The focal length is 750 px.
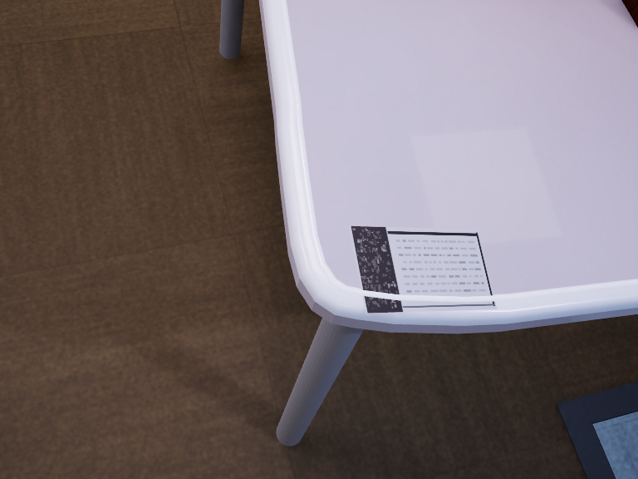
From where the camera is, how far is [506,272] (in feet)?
1.90

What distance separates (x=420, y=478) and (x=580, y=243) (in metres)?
0.74

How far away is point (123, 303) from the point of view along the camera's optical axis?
4.248ft

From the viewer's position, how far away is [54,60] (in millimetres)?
1501

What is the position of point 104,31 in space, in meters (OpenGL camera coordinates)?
(-0.443, 0.429, -1.551)

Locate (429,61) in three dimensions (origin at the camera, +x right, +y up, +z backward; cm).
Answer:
(9.7, 15.7, -66.4)

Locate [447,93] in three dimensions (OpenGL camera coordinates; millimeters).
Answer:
(111, 126, -651)

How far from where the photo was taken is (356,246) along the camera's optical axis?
1.871 ft

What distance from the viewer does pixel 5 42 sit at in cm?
150.3

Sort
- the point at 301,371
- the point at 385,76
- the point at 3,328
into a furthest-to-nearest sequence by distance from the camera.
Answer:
the point at 3,328 > the point at 301,371 > the point at 385,76

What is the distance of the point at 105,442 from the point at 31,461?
0.11 metres

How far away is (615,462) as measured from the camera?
1289 mm

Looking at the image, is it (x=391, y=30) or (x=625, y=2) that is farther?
(x=625, y=2)

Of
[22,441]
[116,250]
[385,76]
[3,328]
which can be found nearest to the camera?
[385,76]

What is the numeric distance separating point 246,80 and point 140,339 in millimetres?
588

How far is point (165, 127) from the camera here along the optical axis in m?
1.47

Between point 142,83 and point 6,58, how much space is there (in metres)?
0.27

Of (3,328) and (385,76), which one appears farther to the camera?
(3,328)

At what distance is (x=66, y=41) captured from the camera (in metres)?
1.53

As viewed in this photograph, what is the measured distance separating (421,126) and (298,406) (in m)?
0.51

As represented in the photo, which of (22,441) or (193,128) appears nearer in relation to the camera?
(22,441)

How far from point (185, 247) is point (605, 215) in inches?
34.72

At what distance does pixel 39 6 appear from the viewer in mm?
1556
